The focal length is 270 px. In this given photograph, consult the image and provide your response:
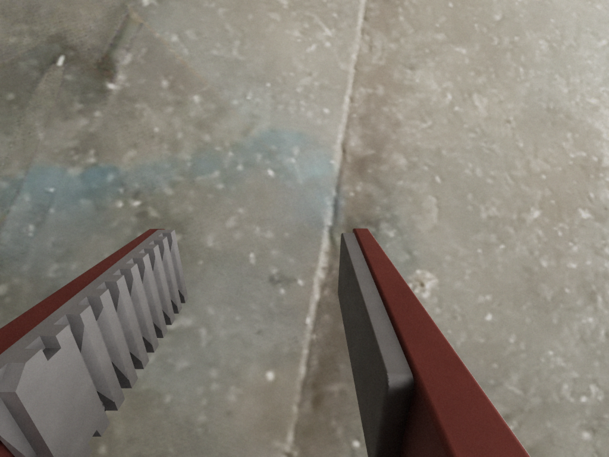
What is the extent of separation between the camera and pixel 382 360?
0.105 feet

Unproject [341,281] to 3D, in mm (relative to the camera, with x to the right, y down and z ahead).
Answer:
(9, 13, 67)

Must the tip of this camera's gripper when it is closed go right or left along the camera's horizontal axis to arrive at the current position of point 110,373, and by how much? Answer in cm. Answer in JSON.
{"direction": "left", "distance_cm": 2.0}

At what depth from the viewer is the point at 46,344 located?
3.5 cm

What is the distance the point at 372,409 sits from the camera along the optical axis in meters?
0.036

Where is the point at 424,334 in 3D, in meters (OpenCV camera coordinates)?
(0.015, 0.014, 0.035)

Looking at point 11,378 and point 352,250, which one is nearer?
point 11,378

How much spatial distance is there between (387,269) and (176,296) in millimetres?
50

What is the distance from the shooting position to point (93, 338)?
4.0cm

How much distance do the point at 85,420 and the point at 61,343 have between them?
1.3cm

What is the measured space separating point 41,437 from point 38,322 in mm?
14

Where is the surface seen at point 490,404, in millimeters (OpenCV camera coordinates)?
(18, 17, 27)

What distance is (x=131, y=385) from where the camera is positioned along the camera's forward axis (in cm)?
4.9

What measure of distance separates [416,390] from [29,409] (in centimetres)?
4.3

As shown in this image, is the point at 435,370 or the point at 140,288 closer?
the point at 435,370

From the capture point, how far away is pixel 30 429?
1.26 inches

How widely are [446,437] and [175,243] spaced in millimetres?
62

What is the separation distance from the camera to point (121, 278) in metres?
0.046

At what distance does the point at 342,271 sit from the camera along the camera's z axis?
6.4 centimetres

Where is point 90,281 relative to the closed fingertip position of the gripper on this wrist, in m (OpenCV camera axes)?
(-0.025, 0.000, -0.024)

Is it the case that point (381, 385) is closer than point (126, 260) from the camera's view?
Yes

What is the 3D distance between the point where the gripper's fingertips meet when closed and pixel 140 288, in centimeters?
2.7

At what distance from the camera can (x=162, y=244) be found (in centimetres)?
6.0
